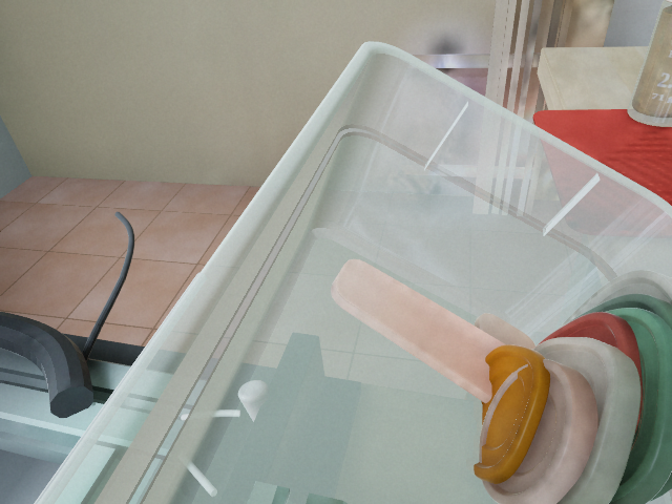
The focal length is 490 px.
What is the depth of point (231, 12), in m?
1.736
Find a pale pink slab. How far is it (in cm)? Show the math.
Position in the image: (447, 350)
Endpoints: (340, 270), (489, 369)
Apparent span = √((489 − 340)² + (369 − 270)²) = 179 px
True span ≈ 9.9 cm
Depth = focal length × true span ÷ apparent span = 490 × 9.9 ÷ 179 = 27.1 cm
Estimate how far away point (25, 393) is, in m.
0.235
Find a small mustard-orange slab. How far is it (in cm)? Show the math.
Position in the image: (500, 453)
Endpoints: (506, 480), (520, 345)
Apparent span = √((520 − 506)² + (480 − 345)²) = 136 px
True span ≈ 6.3 cm
Depth = focal length × true span ÷ apparent span = 490 × 6.3 ÷ 136 = 22.7 cm
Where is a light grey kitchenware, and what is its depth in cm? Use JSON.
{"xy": [612, 445], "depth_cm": 18.2}
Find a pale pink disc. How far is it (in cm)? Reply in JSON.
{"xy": [547, 477], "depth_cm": 18.8}
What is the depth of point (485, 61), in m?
1.554
